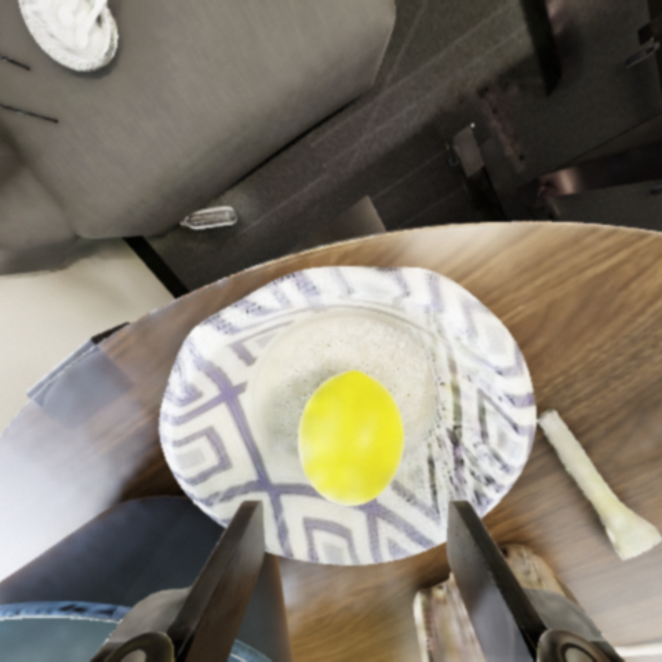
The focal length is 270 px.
- How far apart are the fingertips and pixel column 396, row 359? Round it.
- around 7 cm
- How far apart are the fingertips and the cream utensil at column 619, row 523? Round it.
- around 19 cm
- How far apart are the fingertips and the lemon? Round it.
- around 4 cm
